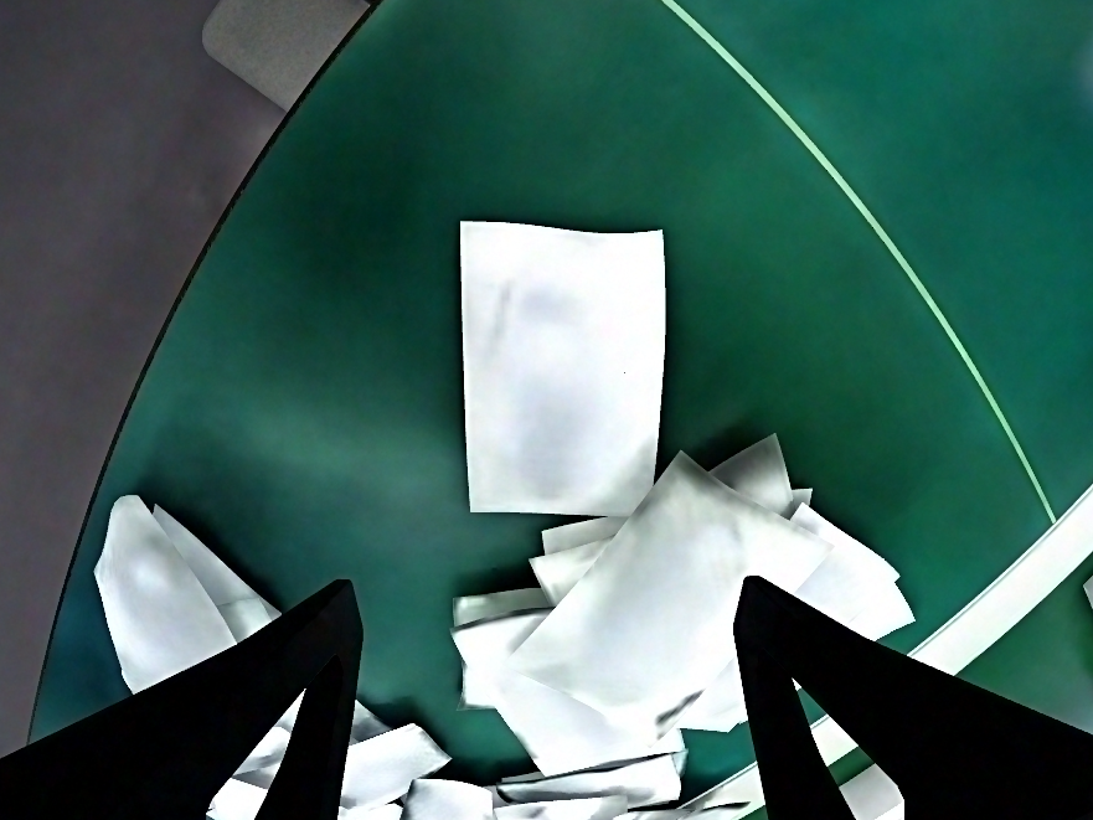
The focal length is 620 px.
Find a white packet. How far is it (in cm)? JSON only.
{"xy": [551, 437], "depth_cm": 17.4}
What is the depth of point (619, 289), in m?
0.157
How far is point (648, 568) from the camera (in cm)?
16.7
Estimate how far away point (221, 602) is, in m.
0.199
